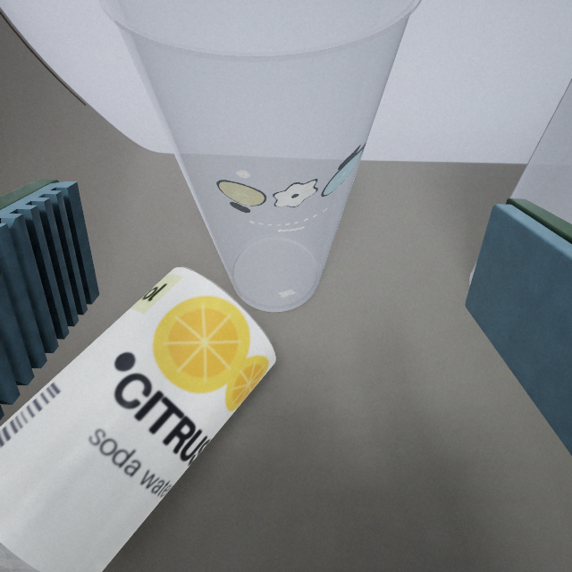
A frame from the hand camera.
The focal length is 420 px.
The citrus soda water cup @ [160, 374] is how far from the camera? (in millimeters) 142 mm
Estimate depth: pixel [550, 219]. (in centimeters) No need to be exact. 7 cm
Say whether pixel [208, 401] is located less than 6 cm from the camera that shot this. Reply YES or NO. NO
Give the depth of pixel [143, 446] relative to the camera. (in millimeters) 136 mm
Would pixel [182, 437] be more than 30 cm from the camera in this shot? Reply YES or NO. NO
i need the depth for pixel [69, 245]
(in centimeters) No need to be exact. 8 cm
